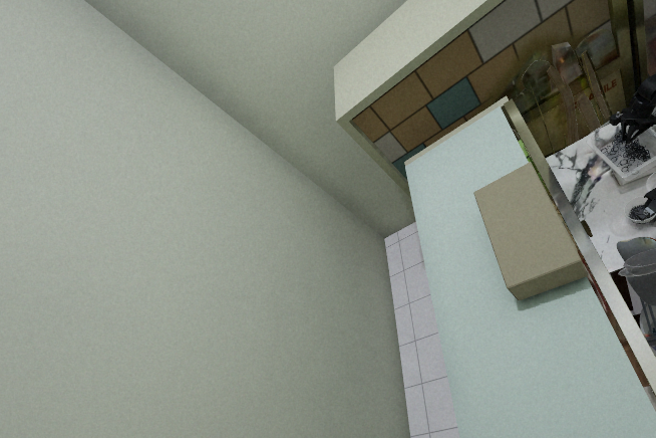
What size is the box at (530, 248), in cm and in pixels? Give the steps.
True span ≈ 35.7 cm
Edges: (497, 179), (551, 289)
Span in the image = √((551 - 497)² + (289 - 179)²) = 123 px
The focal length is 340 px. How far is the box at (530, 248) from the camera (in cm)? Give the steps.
Depth = focal length · true span / span in the image = 340 · 35.7 / 123 = 98.7 cm
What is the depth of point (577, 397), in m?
0.766
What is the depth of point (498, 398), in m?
0.865
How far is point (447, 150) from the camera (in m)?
1.347
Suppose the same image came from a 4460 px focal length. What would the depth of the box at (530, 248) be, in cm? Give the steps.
Depth = focal length · true span / span in the image = 4460 · 35.7 / 123 = 1294.5 cm
